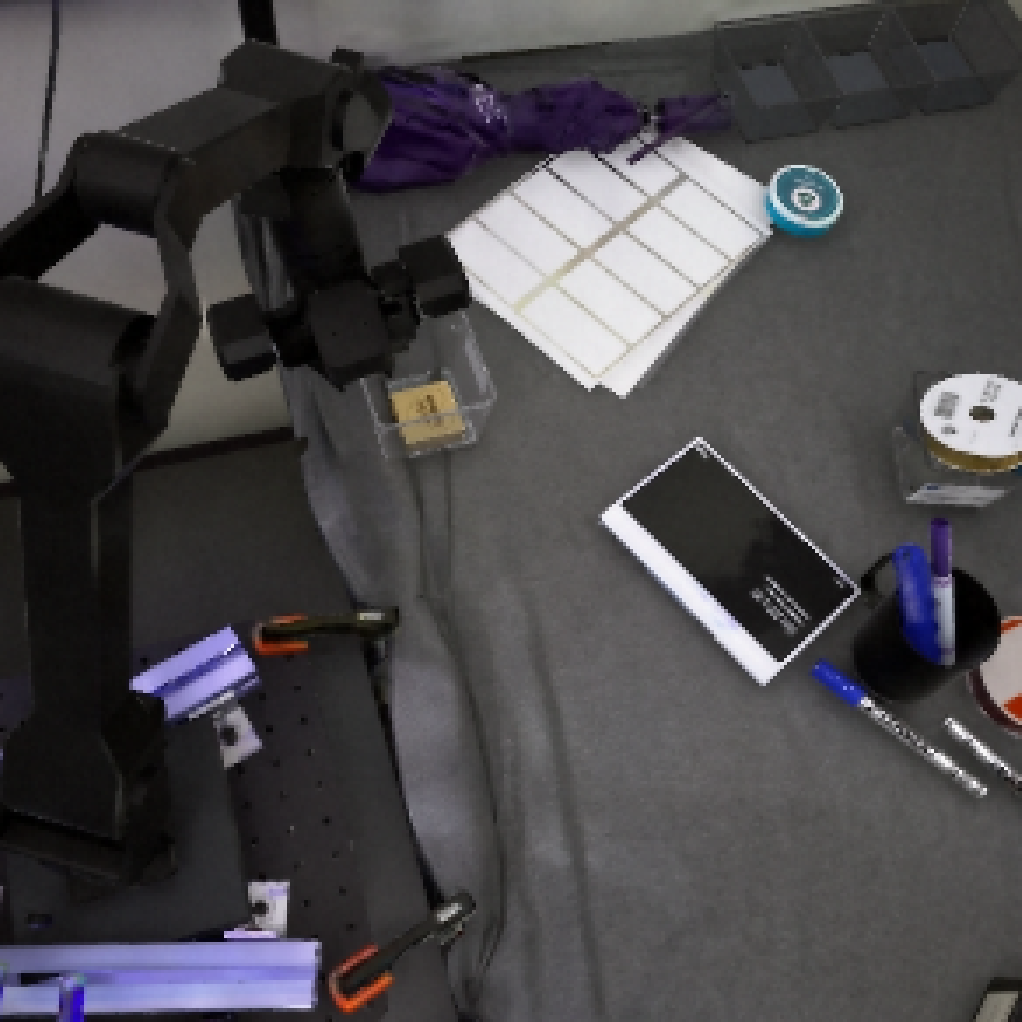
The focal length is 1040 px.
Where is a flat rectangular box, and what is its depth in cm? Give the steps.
Location: (750, 614)
Opposite edges: (651, 474), (811, 639)
Size in pixels = sqrt((811 - 651)^2 + (639 - 474)^2) = 230 px
True size: about 19.2 cm
Depth = focal length * true size / size in pixels = 1040 * 19.2 / 230 = 86.8 cm
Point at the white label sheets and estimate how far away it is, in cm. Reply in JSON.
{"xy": [572, 281], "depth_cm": 98.2}
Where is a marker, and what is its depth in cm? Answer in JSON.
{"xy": [981, 754], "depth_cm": 82.5}
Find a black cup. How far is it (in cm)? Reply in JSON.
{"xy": [904, 684], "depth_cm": 79.6}
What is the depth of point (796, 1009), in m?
0.739
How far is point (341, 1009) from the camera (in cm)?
69.1
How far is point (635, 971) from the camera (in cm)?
73.6
